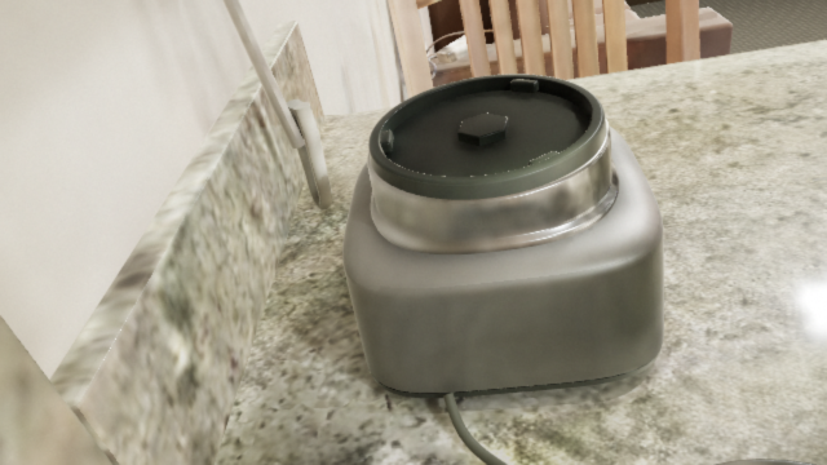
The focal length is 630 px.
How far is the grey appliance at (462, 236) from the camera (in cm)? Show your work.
True size ≈ 15.5 cm
Edges: (342, 247), (662, 220)
Size in the image = √((662 - 342)² + (247 - 220)²) = 321 px
Distance from the camera = focal length · true size / size in the image = 630 · 15.5 / 321 = 30.4 cm
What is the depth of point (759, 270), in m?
0.368
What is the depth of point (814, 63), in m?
0.564
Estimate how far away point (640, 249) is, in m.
0.281
